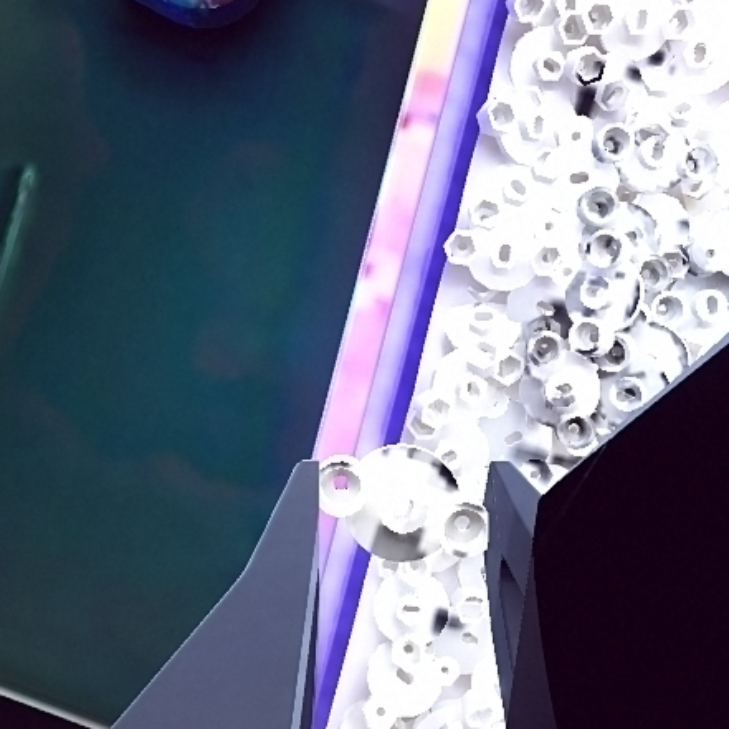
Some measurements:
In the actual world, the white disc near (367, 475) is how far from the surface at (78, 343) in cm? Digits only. 12.6
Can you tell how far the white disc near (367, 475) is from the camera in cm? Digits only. 13.8
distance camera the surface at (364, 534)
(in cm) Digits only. 13.9
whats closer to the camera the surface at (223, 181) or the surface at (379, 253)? surface at (379, 253)
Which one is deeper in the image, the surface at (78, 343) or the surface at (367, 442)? surface at (78, 343)
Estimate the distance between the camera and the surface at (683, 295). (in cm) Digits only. 21.2
